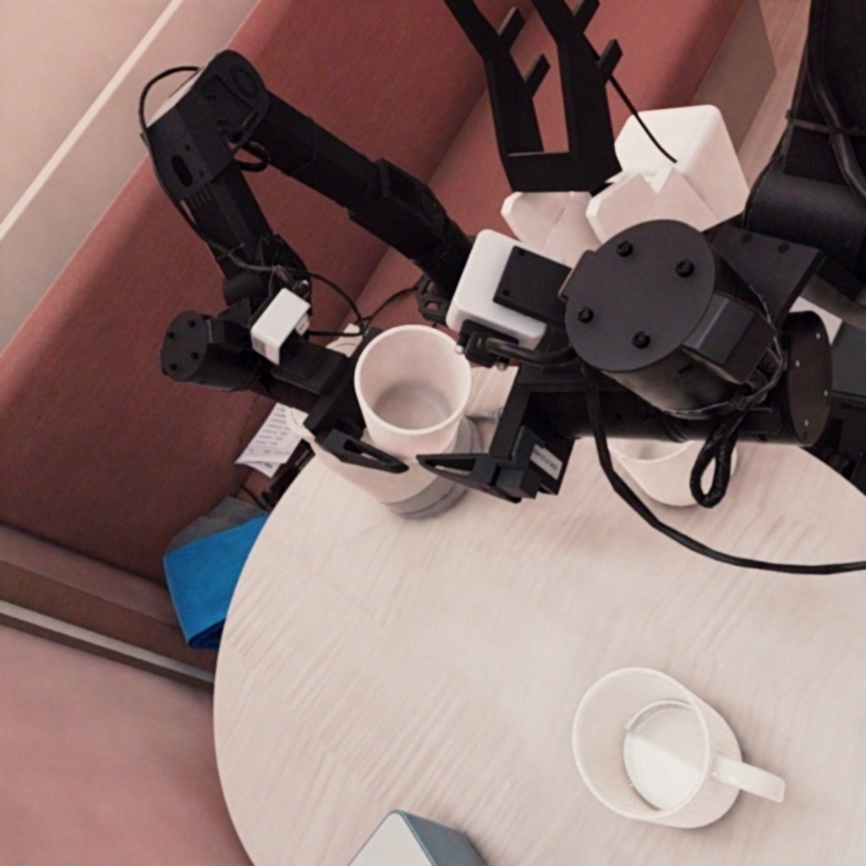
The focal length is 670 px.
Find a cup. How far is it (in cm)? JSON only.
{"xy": [407, 421], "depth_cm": 52.0}
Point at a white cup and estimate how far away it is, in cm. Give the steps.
Pixel: (685, 756)
Endpoints: (617, 812), (717, 713)
Size in the image = sqrt((717 - 617)^2 + (812 - 713)^2) = 141 px
Real size: about 9.7 cm
Depth = focal length * real size / size in the image = 670 * 9.7 / 141 = 46.1 cm
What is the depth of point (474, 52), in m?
1.77
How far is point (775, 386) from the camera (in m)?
0.26
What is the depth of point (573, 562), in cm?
63.1
